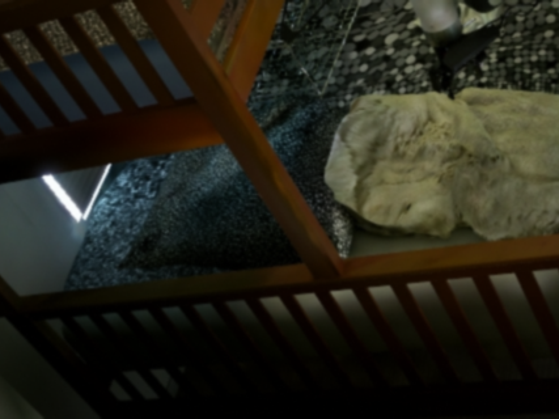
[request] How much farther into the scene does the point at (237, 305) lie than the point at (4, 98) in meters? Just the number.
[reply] 0.50
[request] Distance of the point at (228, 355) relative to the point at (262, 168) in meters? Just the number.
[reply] 0.80
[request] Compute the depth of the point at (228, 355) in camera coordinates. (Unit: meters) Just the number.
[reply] 2.96
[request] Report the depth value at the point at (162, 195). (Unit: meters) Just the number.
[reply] 3.12
